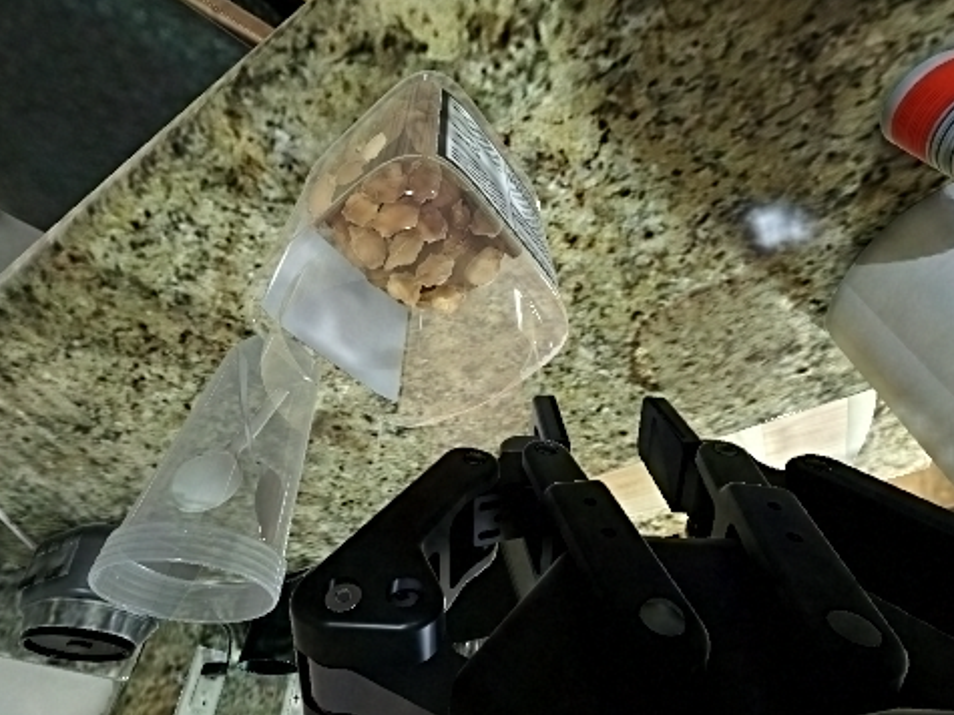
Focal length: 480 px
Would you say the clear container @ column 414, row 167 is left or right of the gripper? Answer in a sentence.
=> To line up with the clear container @ column 414, row 167, the gripper must shift left.
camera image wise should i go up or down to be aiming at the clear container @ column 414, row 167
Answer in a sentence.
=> In the wrist camera frame, the gripper points at the clear container @ column 414, row 167 by going up.
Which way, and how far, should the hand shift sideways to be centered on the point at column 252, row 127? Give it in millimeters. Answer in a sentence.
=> The side-to-side move that centers the gripper on the point at column 252, row 127 is 178 mm to the left.
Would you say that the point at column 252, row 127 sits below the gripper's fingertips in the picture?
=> No.
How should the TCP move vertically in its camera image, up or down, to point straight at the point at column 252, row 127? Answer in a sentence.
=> The gripper, to aim squarely at the point at column 252, row 127, must move in the image up.
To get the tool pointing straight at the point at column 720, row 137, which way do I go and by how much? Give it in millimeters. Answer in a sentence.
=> Relative to where the gripper currently aims, the point at column 720, row 137 lies 99 mm to the right and 113 mm up.
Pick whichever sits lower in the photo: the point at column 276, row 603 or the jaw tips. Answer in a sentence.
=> In the photo, the point at column 276, row 603 appears lower than the jaw tips.
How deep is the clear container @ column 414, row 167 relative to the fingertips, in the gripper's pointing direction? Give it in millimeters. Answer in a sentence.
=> Looking down the gripper's axis, the fingertips are behind the clear container @ column 414, row 167 by 20 mm.
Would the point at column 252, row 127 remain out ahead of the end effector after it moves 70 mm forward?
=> Yes.
